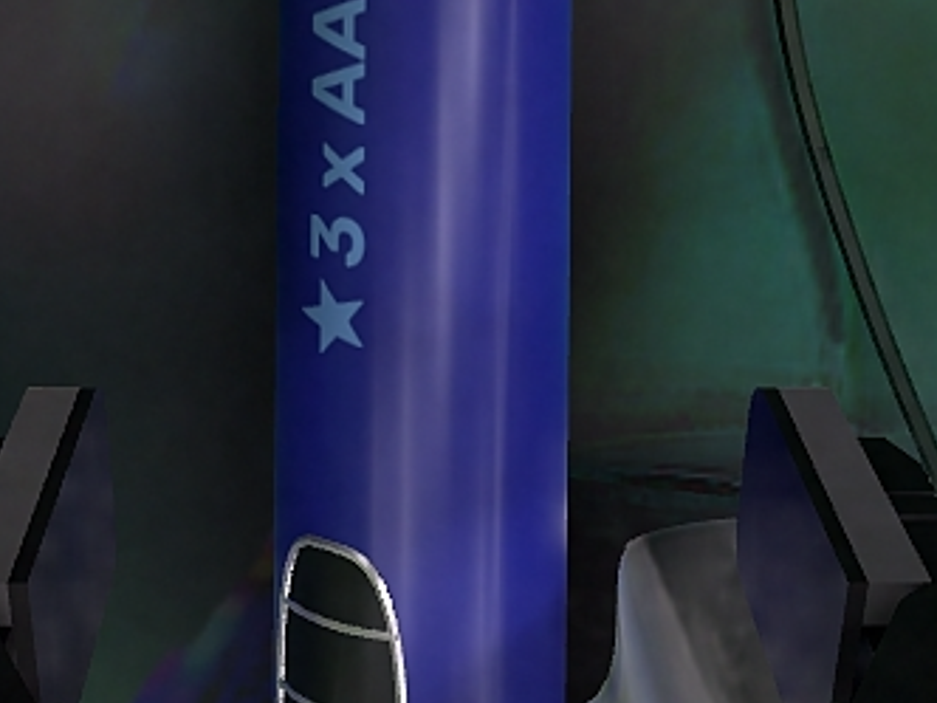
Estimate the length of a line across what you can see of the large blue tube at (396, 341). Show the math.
Physical span ≈ 3.4 cm
Edge pixels: (276, 341), (566, 343)
Span in the image = √((566 - 276)² + (343 - 341)²) = 290 px
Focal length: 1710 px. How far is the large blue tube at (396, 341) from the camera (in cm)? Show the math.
Depth = focal length · physical span / span in the image = 1710 · 3.4 / 290 = 20.0 cm
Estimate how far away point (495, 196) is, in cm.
18.6
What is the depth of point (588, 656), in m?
0.25
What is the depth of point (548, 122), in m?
0.19
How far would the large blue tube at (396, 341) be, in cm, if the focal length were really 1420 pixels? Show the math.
Depth = focal length · physical span / span in the image = 1420 · 3.4 / 290 = 16.6 cm
